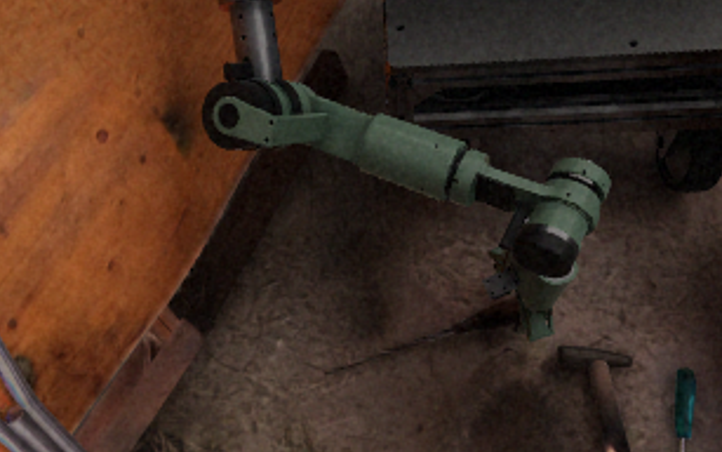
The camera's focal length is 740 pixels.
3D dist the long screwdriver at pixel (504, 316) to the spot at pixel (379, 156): 16 in
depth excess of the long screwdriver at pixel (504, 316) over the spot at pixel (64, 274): 11 in
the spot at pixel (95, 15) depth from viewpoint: 29 in
